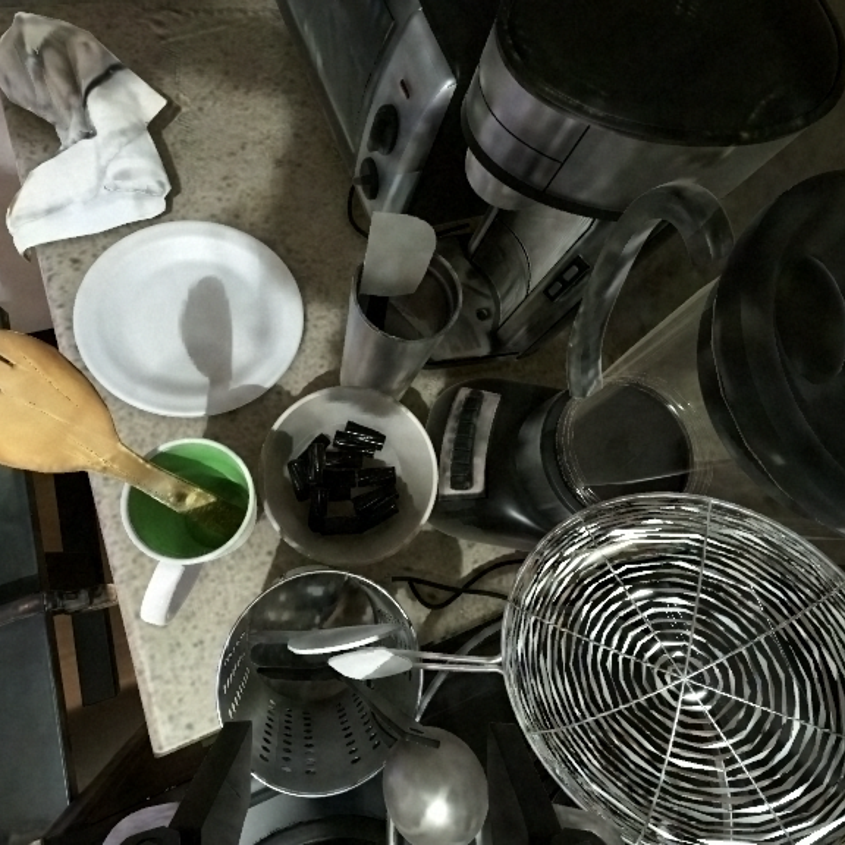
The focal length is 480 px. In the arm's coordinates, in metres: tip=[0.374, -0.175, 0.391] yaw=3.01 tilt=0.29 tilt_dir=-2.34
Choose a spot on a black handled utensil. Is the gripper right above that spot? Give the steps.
Black handled utensil: at (386, 713)
Where the gripper would land: (315, 610)
Gap right in the picture ≈ 0.027 m
Gap up in the picture ≈ -0.028 m
Picture right, in the arm's axes = (cos(yaw), sin(yaw)) = (cos(3.01), sin(3.01)) = (-0.991, 0.131)
Picture up, in the arm's axes = (-sin(yaw), cos(yaw)) = (-0.131, -0.991)
Move = gap right × picture right + gap up × picture up = 0.027 × (-0.991, 0.131) + (-0.028) × (-0.131, -0.991) = (-0.023, 0.031) m
New position = tip + move = (0.374, -0.175) + (-0.023, 0.031) = (0.351, -0.144) m
Distance to move = √((-0.023)² + 0.031²) = 0.039 m
Lined up (within 0.02 m)? 0.039 ≥ 0.02, so no
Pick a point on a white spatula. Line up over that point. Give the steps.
White spatula: at (410, 247)
Where the gripper would land: (315, 610)
Gap right in the picture ≈ 0.044 m
Gap up in the picture ≈ 0.250 m
Picture right, in the arm's axes = (cos(yaw), sin(yaw)) = (cos(3.01), sin(3.01)) = (-0.991, 0.131)
Picture up, in the arm's axes = (-sin(yaw), cos(yaw)) = (-0.131, -0.991)
Move = gap right × picture right + gap up × picture up = 0.044 × (-0.991, 0.131) + 0.250 × (-0.131, -0.991) = (-0.076, -0.242) m
New position = tip + move = (0.374, -0.175) + (-0.076, -0.242) = (0.298, -0.417) m
Distance to move = √((-0.076)² + (-0.242)²) = 0.254 m
Lined up before moving (within 0.02 m)? 0.254 ≥ 0.02, so no
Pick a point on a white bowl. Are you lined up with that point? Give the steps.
White bowl: at (401, 432)
Where the gripper would land: (315, 610)
Gap right in the picture ≈ 0.073 m
Gap up in the picture ≈ 0.164 m
Picture right, in the arm's axes = (cos(yaw), sin(yaw)) = (cos(3.01), sin(3.01)) = (-0.991, 0.131)
Picture up, in the arm's axes = (-sin(yaw), cos(yaw)) = (-0.131, -0.991)
Move = gap right × picture right + gap up × picture up = 0.073 × (-0.991, 0.131) + 0.164 × (-0.131, -0.991) = (-0.094, -0.153) m
New position = tip + move = (0.374, -0.175) + (-0.094, -0.153) = (0.280, -0.328) m
Distance to move = √((-0.094)² + (-0.153)²) = 0.180 m
Lined up (within 0.02 m)? 0.180 ≥ 0.02, so no
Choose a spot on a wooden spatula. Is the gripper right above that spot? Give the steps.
Wooden spatula: at (62, 408)
Where the gripper would land: (315, 610)
Gap right in the picture ≈ -0.147 m
Gap up in the picture ≈ 0.125 m
Picture right, in the arm's axes = (cos(yaw), sin(yaw)) = (cos(3.01), sin(3.01)) = (-0.991, 0.131)
Picture up, in the arm's axes = (-sin(yaw), cos(yaw)) = (-0.131, -0.991)
Move = gap right × picture right + gap up × picture up = -0.147 × (-0.991, 0.131) + 0.125 × (-0.131, -0.991) = (0.129, -0.143) m
New position = tip + move = (0.374, -0.175) + (0.129, -0.143) = (0.503, -0.318) m
Distance to move = √(0.129² + (-0.143)²) = 0.193 m
Lined up (within 0.02 m)? 0.193 ≥ 0.02, so no
